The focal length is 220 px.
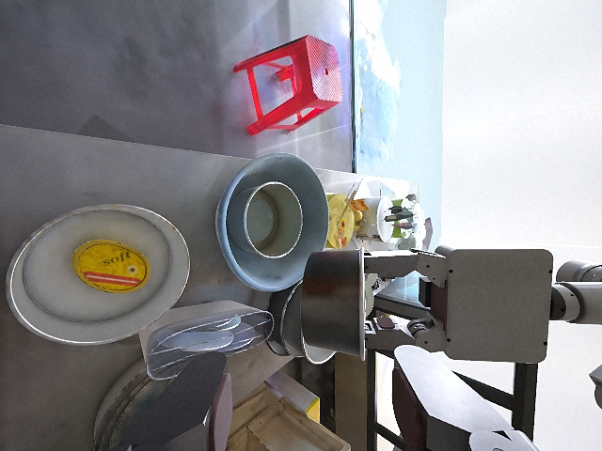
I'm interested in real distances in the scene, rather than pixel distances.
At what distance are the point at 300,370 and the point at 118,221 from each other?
5.528 feet

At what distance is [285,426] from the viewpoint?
1.01m

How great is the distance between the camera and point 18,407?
11.77 inches

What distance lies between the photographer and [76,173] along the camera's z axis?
33.2 centimetres

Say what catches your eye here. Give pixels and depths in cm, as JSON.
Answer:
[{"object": "silver round cake pan", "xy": [39, 327], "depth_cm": 26.9}, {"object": "yellow oval tub", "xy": [111, 263], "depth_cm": 33.0}, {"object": "red plastic stool", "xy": [323, 98], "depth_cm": 108.7}]

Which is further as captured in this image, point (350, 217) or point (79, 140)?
point (350, 217)

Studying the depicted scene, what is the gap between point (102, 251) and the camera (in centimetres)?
32.2

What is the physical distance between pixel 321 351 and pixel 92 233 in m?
0.53

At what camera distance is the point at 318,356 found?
1.777 ft

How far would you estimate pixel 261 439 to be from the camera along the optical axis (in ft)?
2.95

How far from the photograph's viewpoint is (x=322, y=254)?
0.33m

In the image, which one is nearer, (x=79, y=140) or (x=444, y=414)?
(x=444, y=414)

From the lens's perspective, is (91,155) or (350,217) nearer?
(91,155)

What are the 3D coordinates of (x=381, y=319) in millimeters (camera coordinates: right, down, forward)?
(121, 142, 337)

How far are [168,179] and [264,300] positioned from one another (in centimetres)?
33.1

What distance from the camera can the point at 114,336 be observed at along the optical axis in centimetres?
31.8

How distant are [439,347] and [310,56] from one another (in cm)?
117.3

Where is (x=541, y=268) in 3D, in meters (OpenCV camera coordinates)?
(0.306, 0.054, 0.285)
